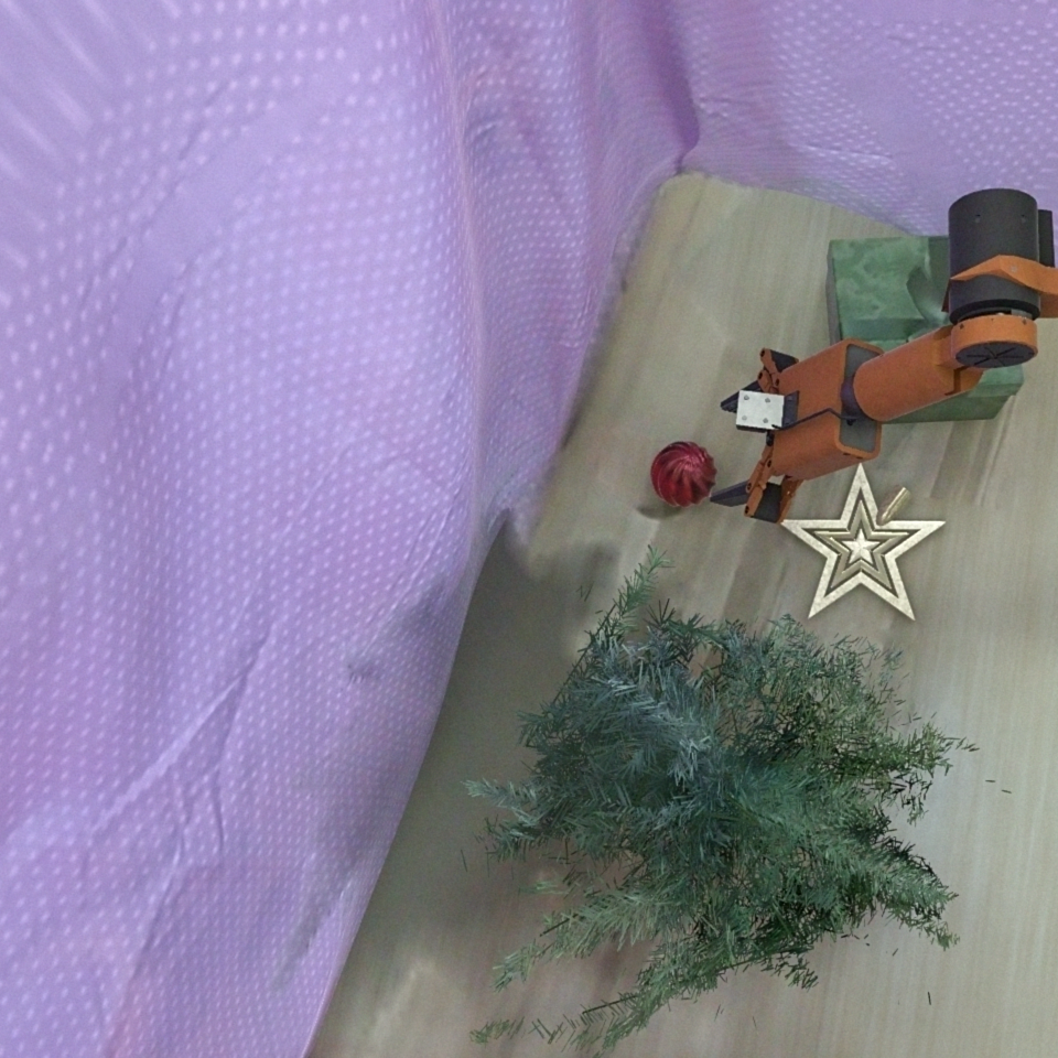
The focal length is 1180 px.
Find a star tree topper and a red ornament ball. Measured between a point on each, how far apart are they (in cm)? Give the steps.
Star tree topper: pixel (902, 498), depth ≈ 105.9 cm
Red ornament ball: pixel (691, 463), depth ≈ 103.2 cm
Difference across the image ≈ 19.2 cm
Depth difference = 105.9 − 103.2 = 2.7 cm
Total distance = √(difference across the image² + depth difference²) = √(19.2² + 2.7²) = 19.4 cm
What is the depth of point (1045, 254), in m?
0.725
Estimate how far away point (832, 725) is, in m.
0.746
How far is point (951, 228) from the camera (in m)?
0.724
